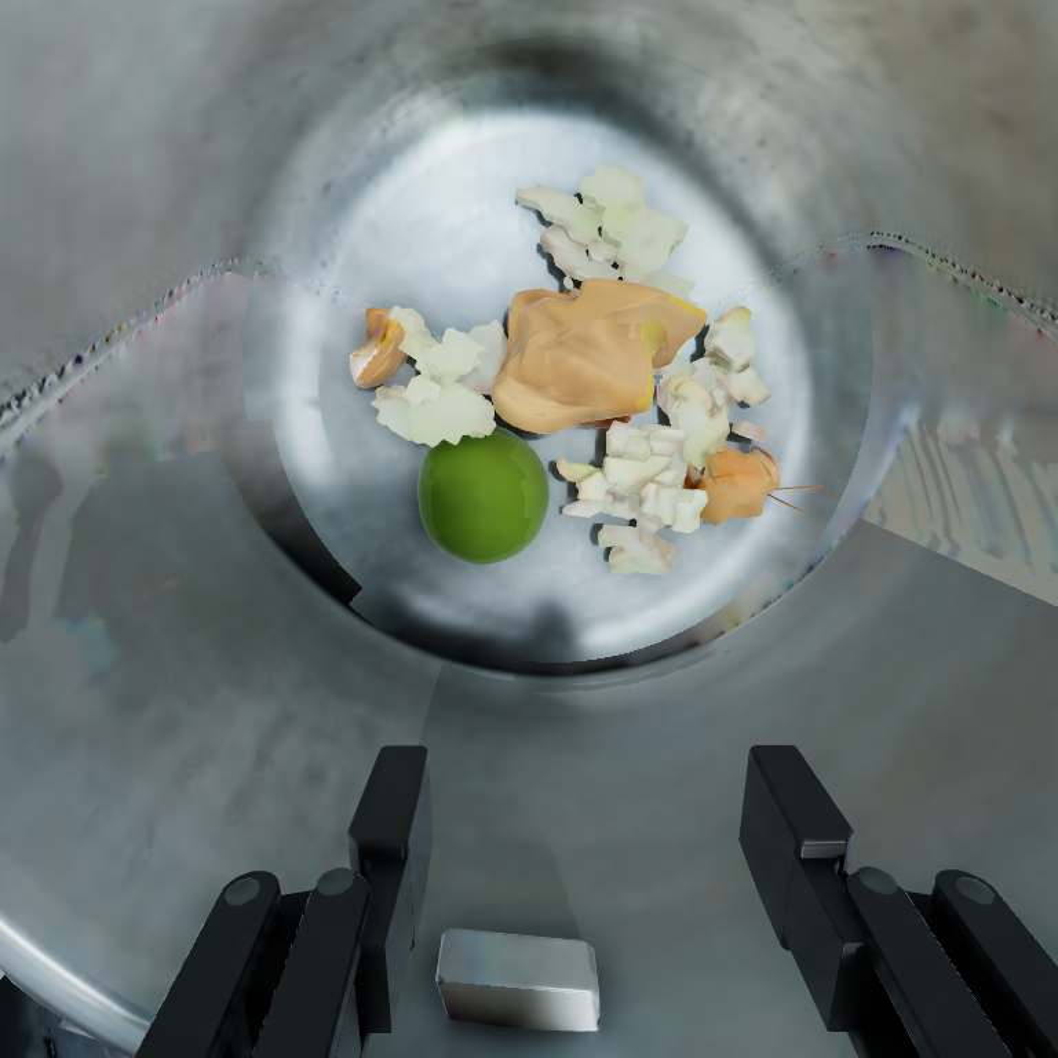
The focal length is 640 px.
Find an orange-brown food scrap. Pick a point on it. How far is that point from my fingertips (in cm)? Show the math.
Where the fingertips would meet: pixel (587, 802), depth ~ 9.8 cm
Orange-brown food scrap: pixel (374, 371), depth ~ 22.2 cm
Ahead = object depth - fingertip depth = 22.2 - 9.8 = 12.4 cm
Right of the fingertips ~ -6.3 cm
Down from the fingertips ~ -9.7 cm
Straight-line distance = sqrt(ahead**2 + right**2 + down**2) = sqrt(12.4**2 + (-6.3)**2 + (-9.7)**2) = 17.0 cm
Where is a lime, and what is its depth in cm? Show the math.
Position in the image: (477, 503)
Edge pixels: (420, 514), (548, 481)
Span in pixels = sqrt((548 - 420)**2 + (514 - 481)**2) = 132 px
Real span ~ 5.0 cm
Distance from the camera = focal length * real span / span in pixels = 640 * 5.0 / 132 = 24.2 cm
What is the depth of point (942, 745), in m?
0.153
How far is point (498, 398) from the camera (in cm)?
20.3
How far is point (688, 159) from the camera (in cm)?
22.4
